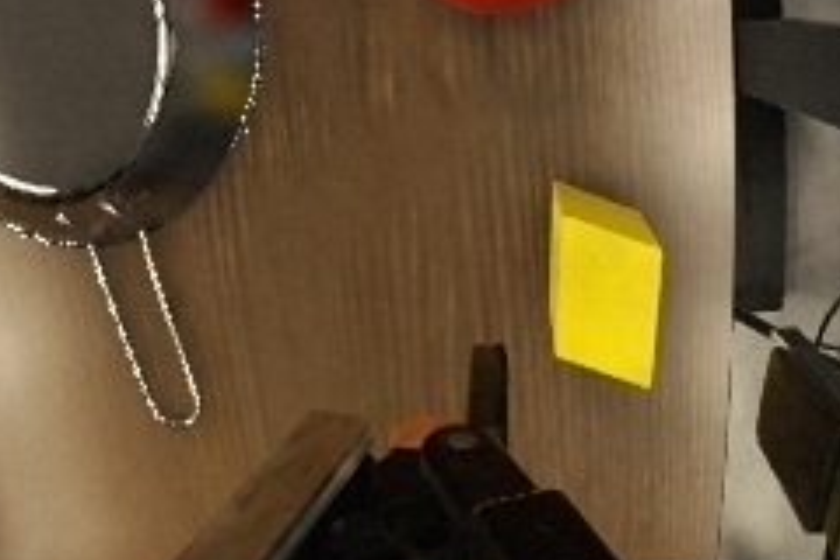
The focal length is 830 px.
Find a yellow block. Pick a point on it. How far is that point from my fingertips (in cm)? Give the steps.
Where the fingertips would meet: at (635, 382), depth ≈ 17.0 cm
Yellow block: at (593, 271), depth ≈ 21.1 cm
Forward = object depth - fingertip depth = 21.1 - 17.0 = 4.1 cm
Right of the fingertips ≈ -0.3 cm
Down from the fingertips ≈ -2.3 cm
Total distance = √(forward² + right² + down²) = √(4.1² + (-0.3)² + (-2.3)²) = 4.7 cm
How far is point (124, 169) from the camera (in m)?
0.23
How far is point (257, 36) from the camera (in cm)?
23.4
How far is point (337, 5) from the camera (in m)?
0.23
